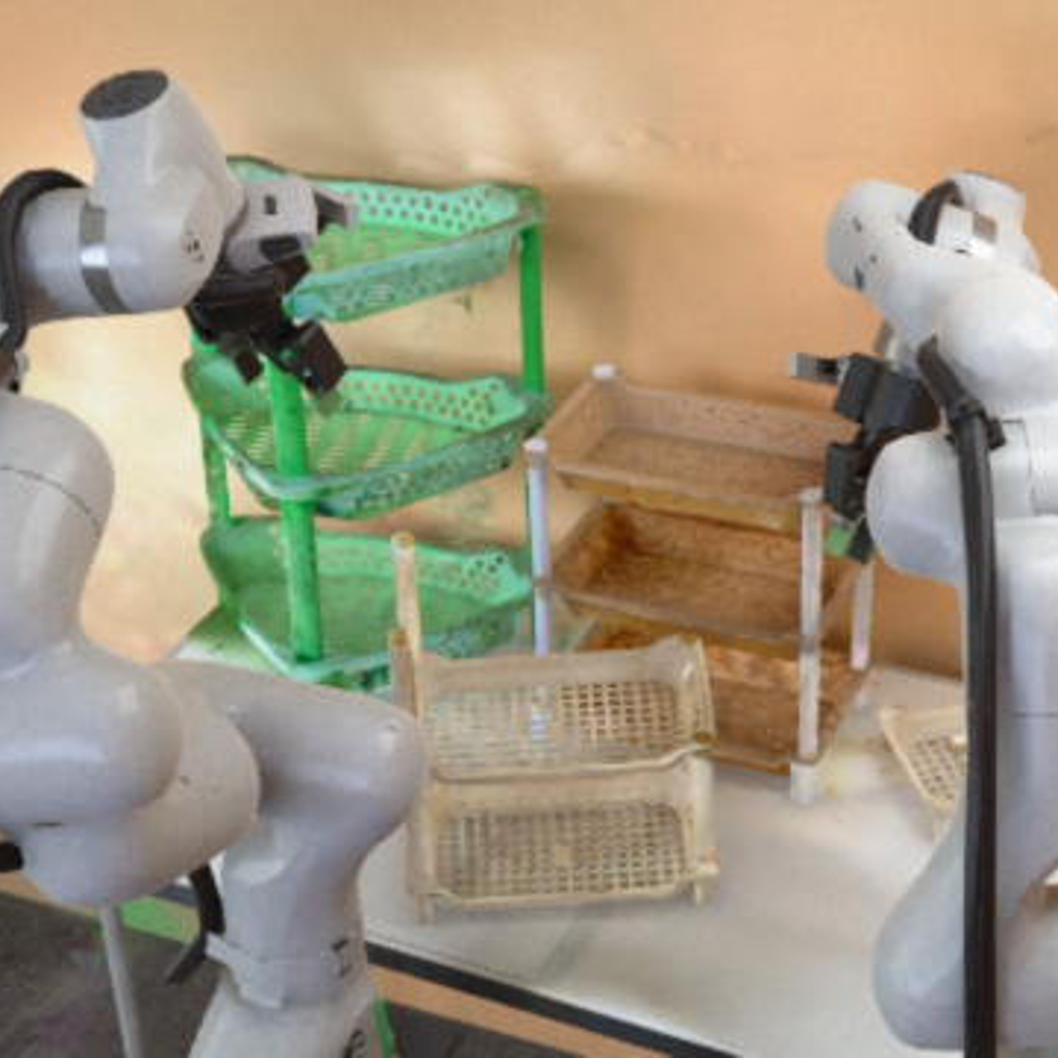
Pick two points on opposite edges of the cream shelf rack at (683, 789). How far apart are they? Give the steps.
True size: about 27.6 cm
Edges: (406, 850), (710, 827)
Size in the image = sqrt((710 - 406)^2 + (850 - 827)^2) = 305 px
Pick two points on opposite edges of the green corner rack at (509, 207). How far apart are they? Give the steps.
True size: about 31.6 cm
Edges: (200, 415), (516, 445)
Size in the image = sqrt((516 - 200)^2 + (445 - 415)^2) = 317 px
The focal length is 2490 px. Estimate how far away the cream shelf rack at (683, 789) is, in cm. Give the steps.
Distance = focal length * true size / size in the image = 2490 * 27.6 / 305 = 225.3 cm
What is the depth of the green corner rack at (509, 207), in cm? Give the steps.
Distance = focal length * true size / size in the image = 2490 * 31.6 / 317 = 248.2 cm
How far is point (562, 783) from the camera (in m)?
2.426
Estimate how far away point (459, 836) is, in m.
2.394
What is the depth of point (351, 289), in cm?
229.6
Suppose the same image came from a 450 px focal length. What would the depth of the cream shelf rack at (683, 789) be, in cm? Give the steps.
Distance = focal length * true size / size in the image = 450 * 27.6 / 305 = 40.7 cm
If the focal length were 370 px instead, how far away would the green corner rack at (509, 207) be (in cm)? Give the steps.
Distance = focal length * true size / size in the image = 370 * 31.6 / 317 = 36.9 cm
